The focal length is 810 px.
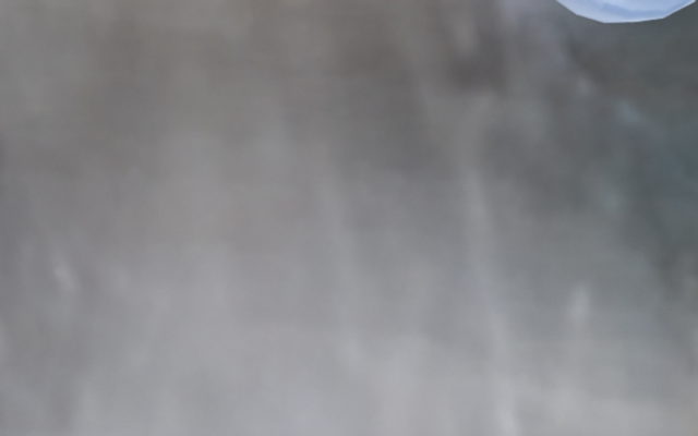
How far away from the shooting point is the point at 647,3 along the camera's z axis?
89mm

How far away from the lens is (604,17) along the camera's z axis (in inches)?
3.79

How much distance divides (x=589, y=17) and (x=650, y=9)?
0.47 inches

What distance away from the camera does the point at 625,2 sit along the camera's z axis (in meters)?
0.089

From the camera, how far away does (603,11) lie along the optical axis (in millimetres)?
91

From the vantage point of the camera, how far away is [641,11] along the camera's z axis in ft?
0.293

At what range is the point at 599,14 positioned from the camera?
0.095 metres

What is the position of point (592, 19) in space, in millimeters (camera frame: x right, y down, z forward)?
(30, -25, 101)

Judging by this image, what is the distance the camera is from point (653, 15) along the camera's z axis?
0.297ft

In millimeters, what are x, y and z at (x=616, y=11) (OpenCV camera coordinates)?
(30, -23, 90)

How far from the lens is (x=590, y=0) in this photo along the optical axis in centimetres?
9.0

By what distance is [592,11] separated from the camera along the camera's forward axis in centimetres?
9.4

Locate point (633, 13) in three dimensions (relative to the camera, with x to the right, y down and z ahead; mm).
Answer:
(31, -23, 90)
